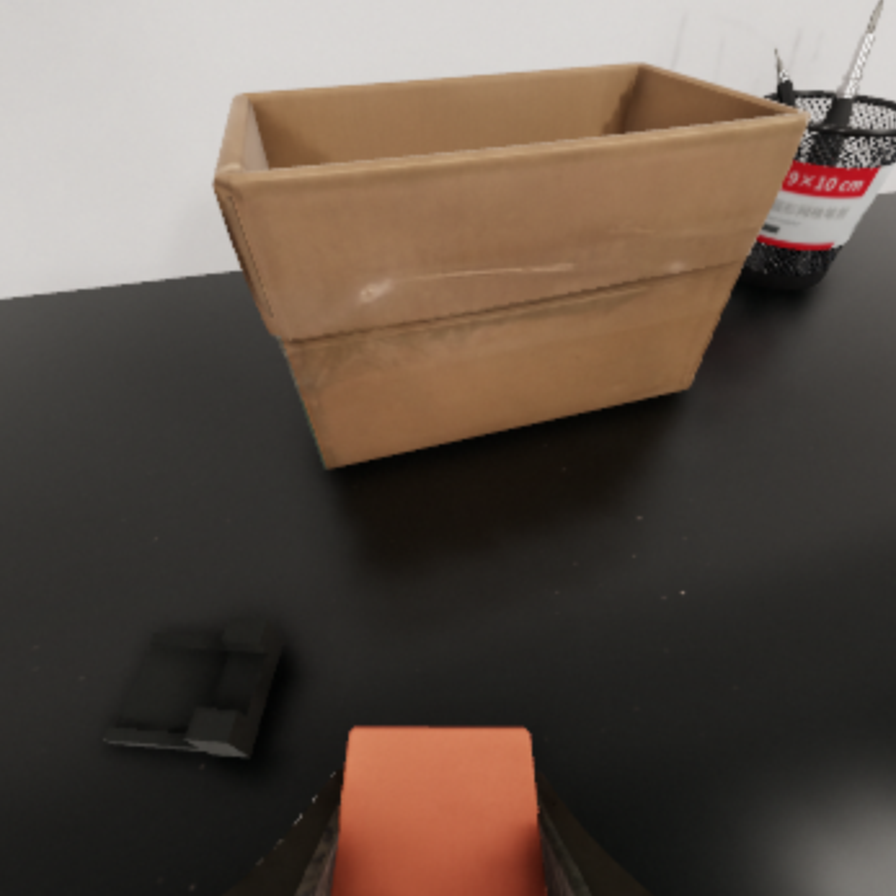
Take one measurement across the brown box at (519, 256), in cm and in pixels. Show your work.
Real size: about 16.1 cm
Edges: (505, 72), (532, 423)
Size in the image = sqrt((532 - 505)^2 + (423 - 72)^2) = 352 px
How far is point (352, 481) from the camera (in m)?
0.224
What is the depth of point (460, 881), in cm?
7.4
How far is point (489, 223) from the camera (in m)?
0.151
